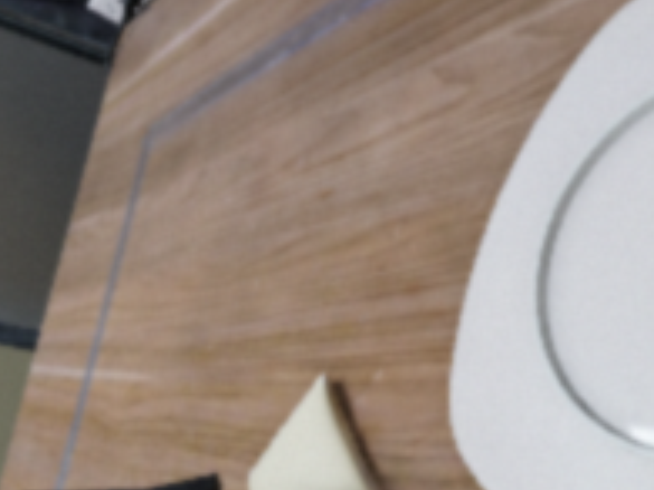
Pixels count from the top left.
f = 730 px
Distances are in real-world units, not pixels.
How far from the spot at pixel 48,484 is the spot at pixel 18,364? They're about 133.2 cm apart.
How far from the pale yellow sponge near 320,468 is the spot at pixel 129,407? They're about 30.6 cm apart.
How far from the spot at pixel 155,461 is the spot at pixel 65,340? They're about 32.0 cm apart.
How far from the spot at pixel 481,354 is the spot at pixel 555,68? They're about 12.9 cm apart.
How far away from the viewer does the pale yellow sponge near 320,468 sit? 33.9 cm, roughly.
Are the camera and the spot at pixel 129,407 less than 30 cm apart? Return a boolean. false
